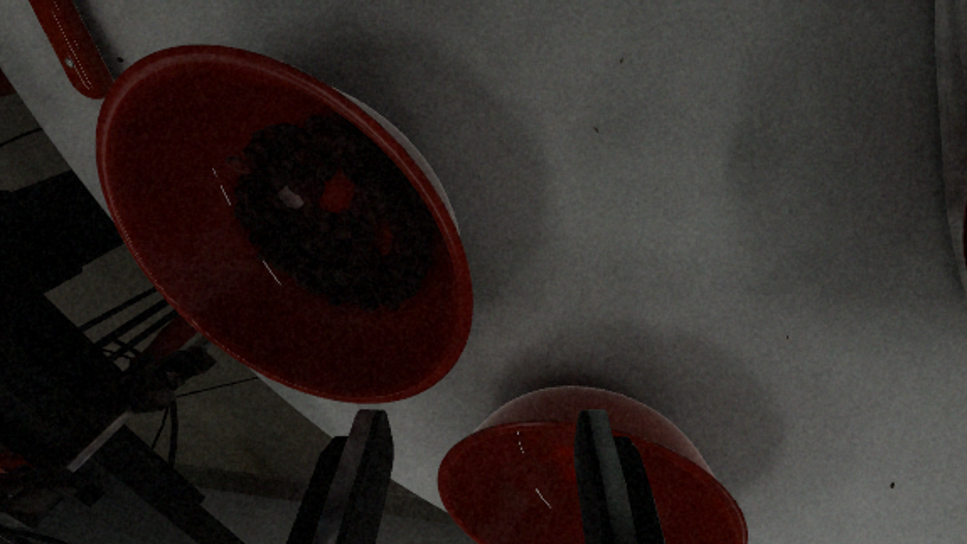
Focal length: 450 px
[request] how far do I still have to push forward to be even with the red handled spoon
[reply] Estimated 0.146m.
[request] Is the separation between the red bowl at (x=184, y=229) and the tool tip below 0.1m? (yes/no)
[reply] No.
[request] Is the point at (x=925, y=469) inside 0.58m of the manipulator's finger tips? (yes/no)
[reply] Yes.
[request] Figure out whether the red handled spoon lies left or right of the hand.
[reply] I'd say left.
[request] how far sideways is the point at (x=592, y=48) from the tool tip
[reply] Roughly 0.038m right.
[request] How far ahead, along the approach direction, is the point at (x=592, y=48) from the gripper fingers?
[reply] About 0.101m along the axis.
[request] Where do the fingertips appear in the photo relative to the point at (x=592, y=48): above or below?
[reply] In the photo, the fingertips are below the point at (x=592, y=48).
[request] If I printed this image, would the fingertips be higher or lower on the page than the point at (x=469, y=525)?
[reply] The fingertips are higher in the image.
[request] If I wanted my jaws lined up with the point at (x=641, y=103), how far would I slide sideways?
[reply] Around 0.058m right.
